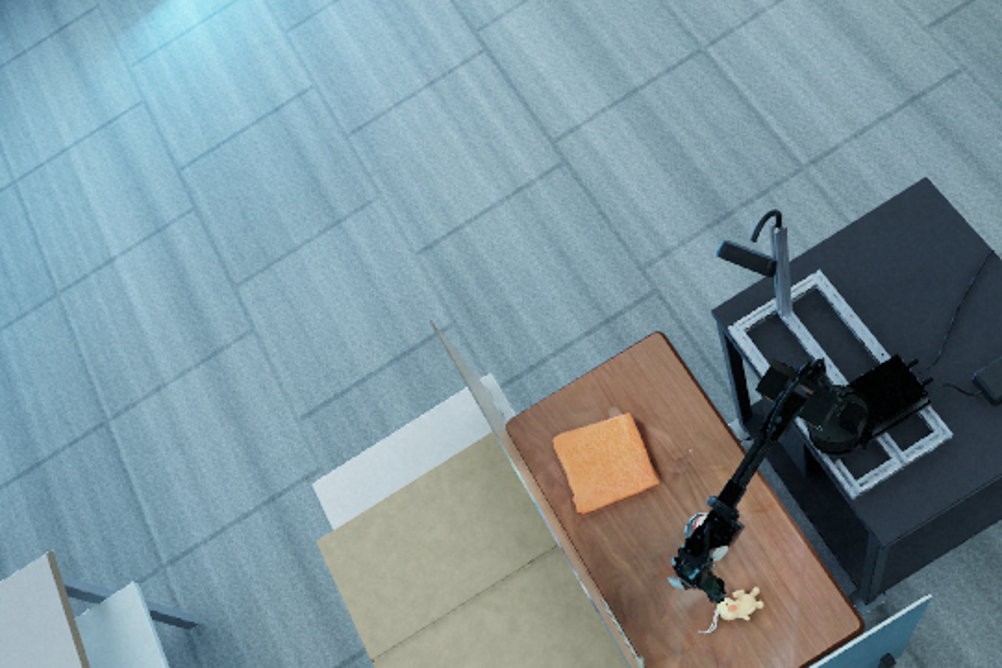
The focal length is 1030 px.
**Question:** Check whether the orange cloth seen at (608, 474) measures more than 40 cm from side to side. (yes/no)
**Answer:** no

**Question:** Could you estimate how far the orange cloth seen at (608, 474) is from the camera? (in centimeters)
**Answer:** 178 cm

